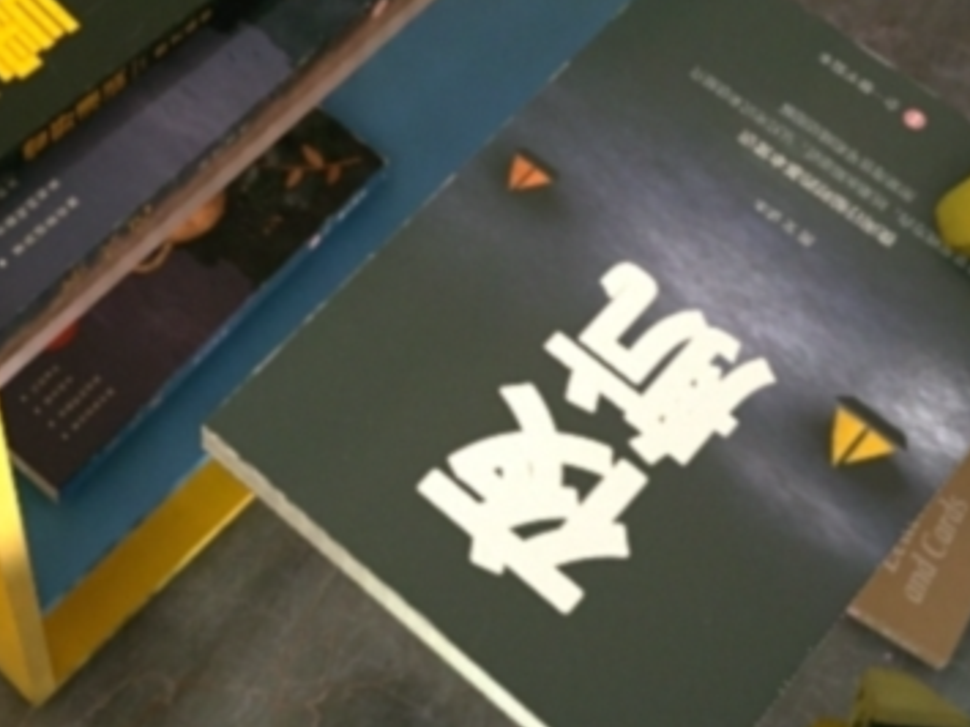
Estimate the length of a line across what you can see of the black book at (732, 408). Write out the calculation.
True size ≈ 14.4 cm
Endpoints: (459, 169), (893, 548)
Size in the image = √((893 − 459)² + (548 − 169)²) = 576 px
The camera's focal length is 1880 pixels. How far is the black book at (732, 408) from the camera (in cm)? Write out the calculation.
Depth = focal length × true size ÷ size in the image = 1880 × 14.4 ÷ 576 = 47.0 cm
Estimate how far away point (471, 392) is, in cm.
47.1
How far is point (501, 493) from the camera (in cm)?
45.8
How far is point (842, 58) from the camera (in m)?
0.52
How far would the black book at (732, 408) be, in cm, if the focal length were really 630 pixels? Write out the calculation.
Depth = focal length × true size ÷ size in the image = 630 × 14.4 ÷ 576 = 15.8 cm
